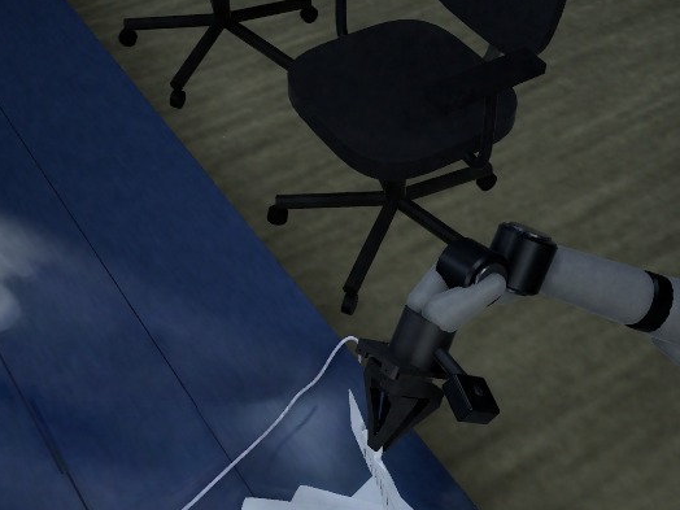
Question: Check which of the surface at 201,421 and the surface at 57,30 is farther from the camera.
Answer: The surface at 57,30 lies farther out.

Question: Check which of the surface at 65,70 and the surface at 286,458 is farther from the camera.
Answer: The surface at 65,70 lies farther out.

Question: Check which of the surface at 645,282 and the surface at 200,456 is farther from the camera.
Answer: The surface at 200,456 lies farther out.

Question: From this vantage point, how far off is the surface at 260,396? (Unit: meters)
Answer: It's roughly 1.53 metres from the lens.

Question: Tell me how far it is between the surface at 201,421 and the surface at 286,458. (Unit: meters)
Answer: 0.14 metres or so.

